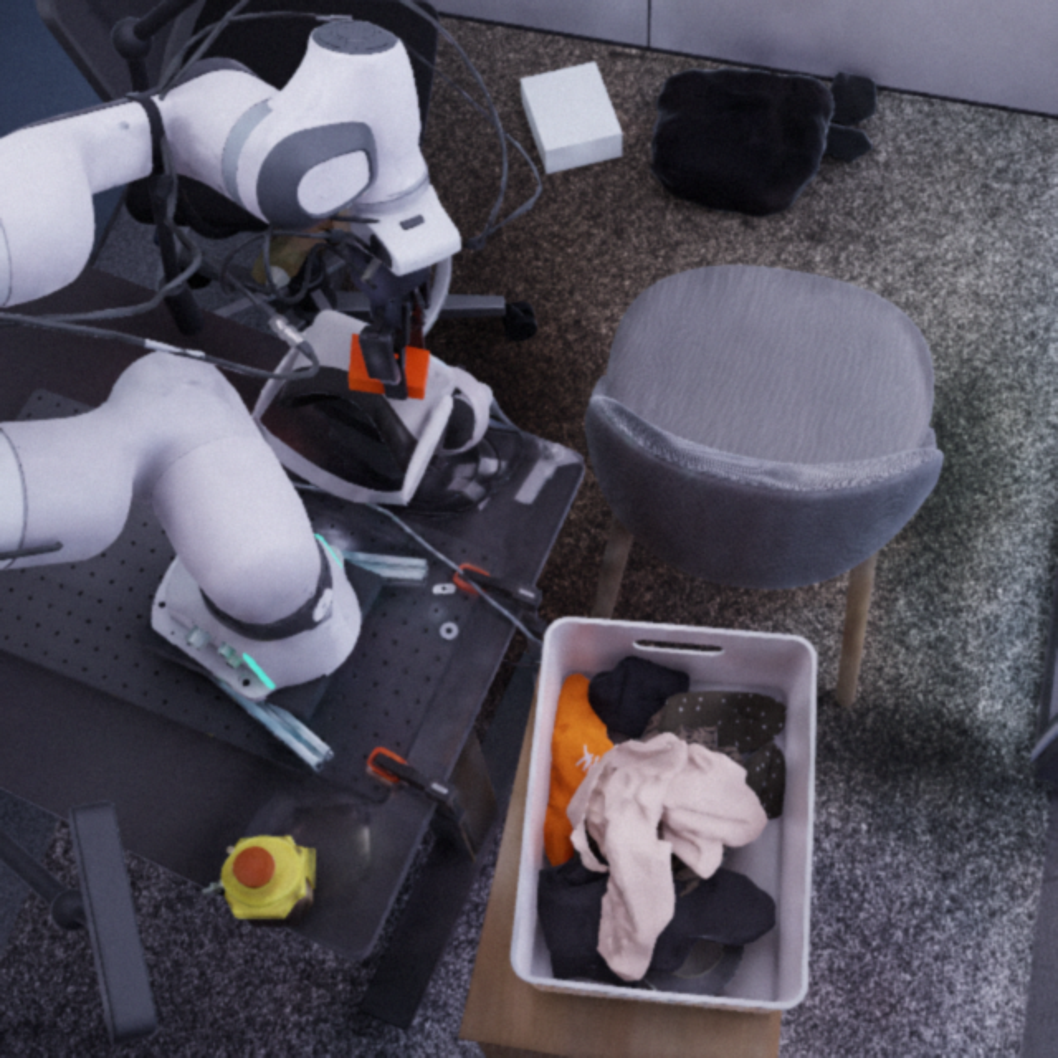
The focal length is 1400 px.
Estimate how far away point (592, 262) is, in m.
2.743
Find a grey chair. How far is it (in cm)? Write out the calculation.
Pixel: (838, 452)
Edge pixels: (588, 404), (910, 517)
Size in pixels = sqrt((910 - 588)^2 + (517 - 404)^2) = 341 px
True size ≈ 44.0 cm
Depth = focal length * true size / size in pixels = 1400 * 44.0 / 341 = 180.6 cm
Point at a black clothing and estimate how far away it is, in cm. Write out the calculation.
Pixel: (629, 710)
Edge pixels: (601, 721), (661, 664)
Size in pixels = sqrt((661 - 601)^2 + (721 - 664)^2) = 83 px
True size ≈ 9.3 cm
Depth = focal length * true size / size in pixels = 1400 * 9.3 / 83 = 156.9 cm
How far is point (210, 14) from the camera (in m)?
2.356
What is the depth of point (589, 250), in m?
2.756
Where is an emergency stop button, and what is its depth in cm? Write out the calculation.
Pixel: (283, 893)
Edge pixels: (229, 855), (312, 905)
Size in pixels = sqrt((312 - 229)^2 + (905 - 855)^2) = 97 px
True size ≈ 10.1 cm
Depth = focal length * true size / size in pixels = 1400 * 10.1 / 97 = 145.8 cm
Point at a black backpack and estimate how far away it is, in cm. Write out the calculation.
Pixel: (752, 131)
Edge pixels: (653, 139), (872, 146)
Size in pixels = sqrt((872 - 653)^2 + (146 - 139)^2) = 219 px
True size ≈ 44.6 cm
Depth = focal length * true size / size in pixels = 1400 * 44.6 / 219 = 285.1 cm
